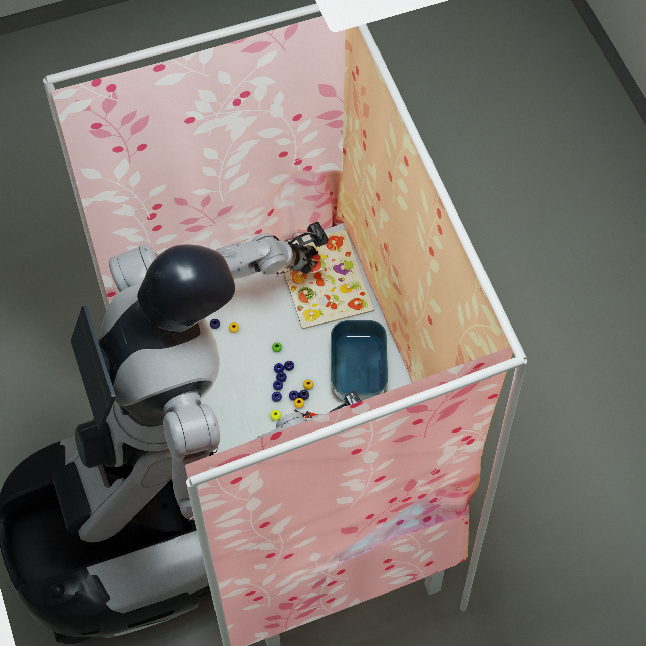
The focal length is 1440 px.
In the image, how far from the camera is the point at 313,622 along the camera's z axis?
4.60 m

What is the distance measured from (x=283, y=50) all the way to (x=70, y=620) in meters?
1.81

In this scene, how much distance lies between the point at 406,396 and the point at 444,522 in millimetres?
903

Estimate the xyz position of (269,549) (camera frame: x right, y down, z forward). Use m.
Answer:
(-0.135, 0.574, 3.646)

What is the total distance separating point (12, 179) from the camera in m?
5.47

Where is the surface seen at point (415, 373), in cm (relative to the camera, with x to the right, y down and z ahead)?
(26.1, 14.2, 407.1)

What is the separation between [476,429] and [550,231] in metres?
1.95

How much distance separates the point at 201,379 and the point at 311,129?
85.6 cm

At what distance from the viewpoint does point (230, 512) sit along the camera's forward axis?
3.35m

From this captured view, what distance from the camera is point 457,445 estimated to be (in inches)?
140.99

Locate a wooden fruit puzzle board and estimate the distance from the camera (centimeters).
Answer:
[346,252], 440.9 centimeters

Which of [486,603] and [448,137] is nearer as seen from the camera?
[486,603]

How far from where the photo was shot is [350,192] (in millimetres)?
4166

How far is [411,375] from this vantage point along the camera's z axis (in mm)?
4145

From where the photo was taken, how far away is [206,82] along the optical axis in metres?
3.69

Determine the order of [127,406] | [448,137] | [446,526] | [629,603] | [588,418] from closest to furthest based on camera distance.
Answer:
[127,406] < [446,526] < [629,603] < [588,418] < [448,137]

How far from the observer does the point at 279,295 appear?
171.01 inches

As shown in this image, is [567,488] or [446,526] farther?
[567,488]
